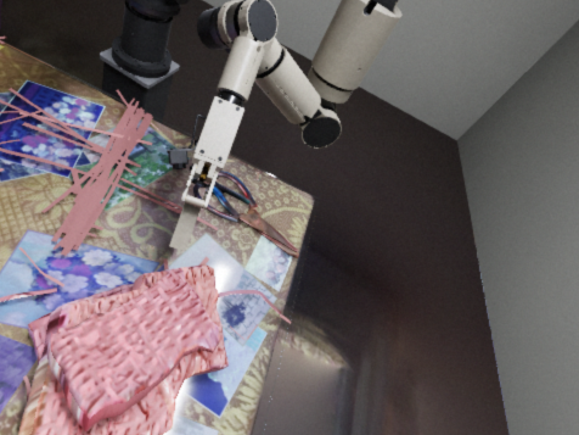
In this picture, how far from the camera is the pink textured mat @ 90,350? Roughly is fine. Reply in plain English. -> The distance from the camera to the pink textured mat @ 90,350 is 0.40 m.
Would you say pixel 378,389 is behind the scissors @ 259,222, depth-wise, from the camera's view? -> Yes.
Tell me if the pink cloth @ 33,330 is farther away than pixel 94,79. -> No.
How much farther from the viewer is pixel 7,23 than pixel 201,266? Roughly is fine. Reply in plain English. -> Compared with pixel 201,266, pixel 7,23 is farther from the lens by 1.24 m.
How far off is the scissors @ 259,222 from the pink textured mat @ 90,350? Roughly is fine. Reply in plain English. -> distance from the pink textured mat @ 90,350 to the scissors @ 259,222 is roughly 0.34 m
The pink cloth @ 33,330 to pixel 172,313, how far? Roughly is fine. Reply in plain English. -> From the pink cloth @ 33,330 to pixel 172,313 it is 0.15 m.
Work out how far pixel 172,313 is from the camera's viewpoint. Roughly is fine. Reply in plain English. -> The estimated depth of pixel 172,313 from the camera is 0.46 m.
